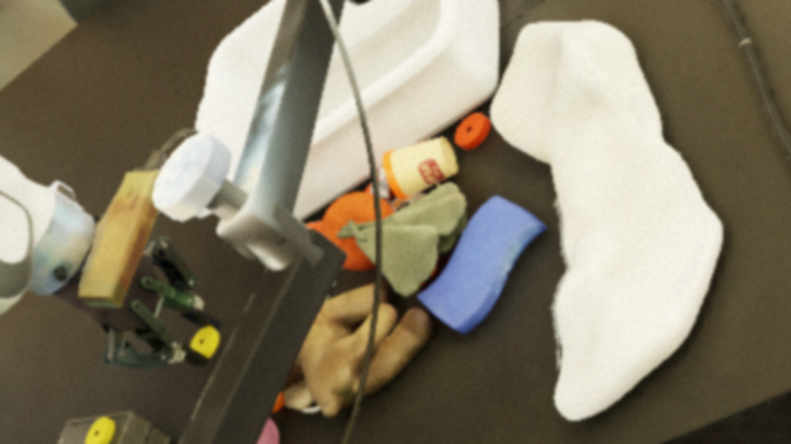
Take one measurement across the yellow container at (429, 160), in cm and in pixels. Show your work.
Real size ≈ 6.1 cm
Opposite edges: (393, 177), (452, 151)
Size in the image = √((452 − 393)² + (177 − 151)²) = 64 px
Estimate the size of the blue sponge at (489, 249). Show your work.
Real size ≈ 11.4 cm
Opposite edges: (442, 320), (520, 206)
Size in the image = √((520 − 442)² + (320 − 206)²) = 138 px
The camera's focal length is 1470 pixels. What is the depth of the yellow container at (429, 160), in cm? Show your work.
Distance from the camera = focal length × real size ÷ size in the image = 1470 × 6.1 ÷ 64 = 140.1 cm
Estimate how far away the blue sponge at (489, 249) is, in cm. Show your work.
Distance from the camera = focal length × real size ÷ size in the image = 1470 × 11.4 ÷ 138 = 121.4 cm
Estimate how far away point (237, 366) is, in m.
0.54
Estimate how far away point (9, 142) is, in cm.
235.0
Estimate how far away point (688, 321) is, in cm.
99.8
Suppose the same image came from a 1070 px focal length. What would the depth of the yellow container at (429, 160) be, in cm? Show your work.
Distance from the camera = focal length × real size ÷ size in the image = 1070 × 6.1 ÷ 64 = 102.0 cm
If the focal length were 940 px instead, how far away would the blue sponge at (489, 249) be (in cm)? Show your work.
Distance from the camera = focal length × real size ÷ size in the image = 940 × 11.4 ÷ 138 = 77.7 cm
